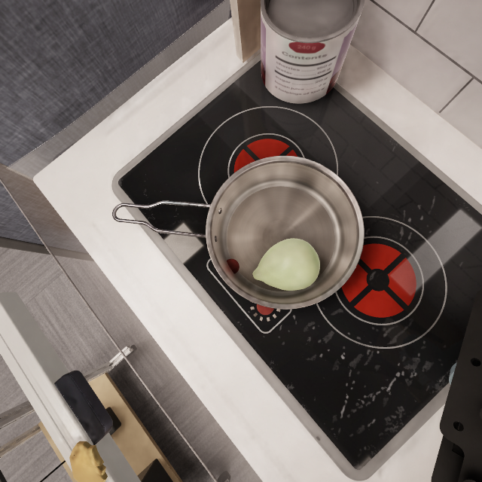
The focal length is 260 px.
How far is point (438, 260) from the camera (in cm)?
18.2
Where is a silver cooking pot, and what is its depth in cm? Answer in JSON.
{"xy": [294, 192], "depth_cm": 19.7}
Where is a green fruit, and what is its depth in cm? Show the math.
Position in the image: (282, 265)
Endpoints: (265, 253), (317, 276)
Size in pixels = √((317 − 265)² + (276 − 253)²) = 57 px
Real size ≈ 3.5 cm
Distance = focal length × real size / size in pixels = 260 × 3.5 / 57 = 16.0 cm
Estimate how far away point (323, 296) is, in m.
0.156
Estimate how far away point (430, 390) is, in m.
0.168
